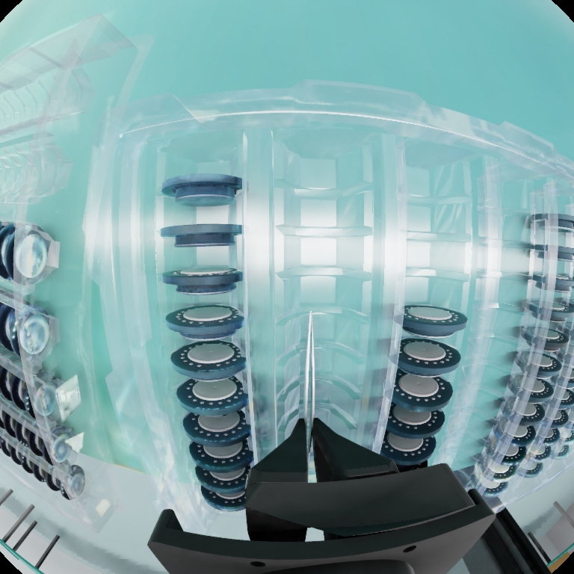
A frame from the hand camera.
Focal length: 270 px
- Give the depth of point 423,454 relative to the camera. I need it in mm.
- 117 mm
- Give the depth of point 319,506 relative to the camera. I need it in mm.
- 60 mm
- Give the depth of point 568,395 relative to the camera. I need it in mm.
- 123 mm
- Give the depth of point 483,110 relative to the camera. I need it in mm.
- 121 mm
- Give the depth of point 186,94 relative to the camera. I need it in mm.
- 123 mm
- Give the depth of point 442,417 relative to the camera. I need it in mm.
- 120 mm
